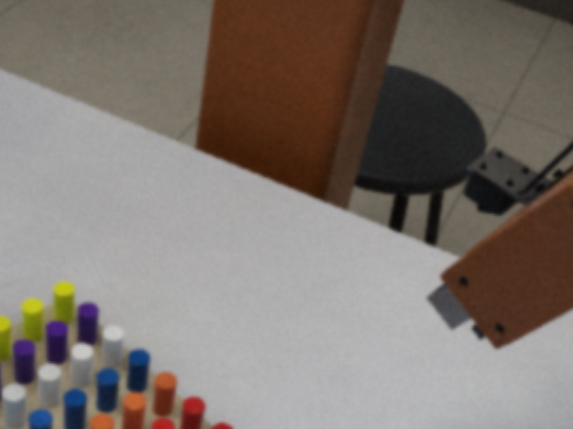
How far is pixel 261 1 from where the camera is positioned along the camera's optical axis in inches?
32.74

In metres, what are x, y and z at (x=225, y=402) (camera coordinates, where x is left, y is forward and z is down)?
(0.043, 0.664, 0.130)

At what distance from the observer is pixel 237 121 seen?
911 millimetres

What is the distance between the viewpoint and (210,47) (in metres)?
0.882

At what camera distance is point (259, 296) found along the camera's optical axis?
74.9 cm

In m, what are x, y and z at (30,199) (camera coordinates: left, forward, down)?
(0.209, 0.792, -0.012)

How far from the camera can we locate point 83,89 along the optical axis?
2.229m

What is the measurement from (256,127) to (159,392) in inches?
14.01

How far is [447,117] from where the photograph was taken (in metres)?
1.519

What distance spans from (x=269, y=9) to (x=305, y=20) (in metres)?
0.033

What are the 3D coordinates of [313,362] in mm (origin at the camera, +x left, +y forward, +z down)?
(-20, 706, 108)

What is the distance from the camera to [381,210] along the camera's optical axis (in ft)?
6.785

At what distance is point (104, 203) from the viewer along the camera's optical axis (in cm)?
80.3

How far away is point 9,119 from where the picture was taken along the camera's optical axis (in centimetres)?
87.0
